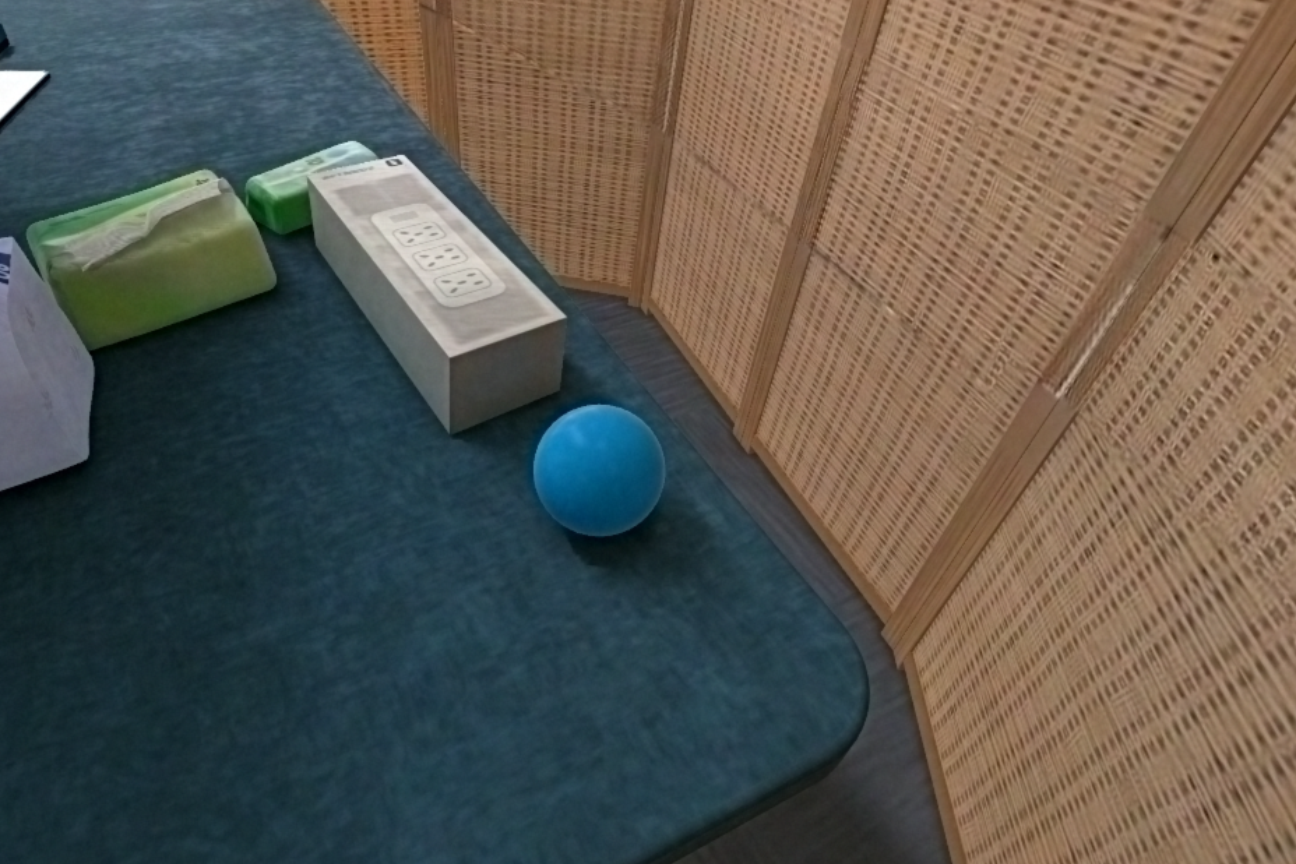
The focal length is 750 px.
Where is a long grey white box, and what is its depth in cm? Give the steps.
Pixel: (393, 239)
Opposite edges: (372, 325), (491, 241)
Apparent span = sqrt((491 - 372)^2 + (325 - 241)^2) = 146 px
Physical span ≈ 10.0 cm
Depth = focal length * physical span / apparent span = 750 * 10.0 / 146 = 51.4 cm
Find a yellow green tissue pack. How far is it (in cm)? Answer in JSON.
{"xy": [197, 261], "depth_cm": 49.9}
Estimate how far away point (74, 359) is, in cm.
44.2
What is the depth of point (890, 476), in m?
1.13
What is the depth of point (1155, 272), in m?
0.70
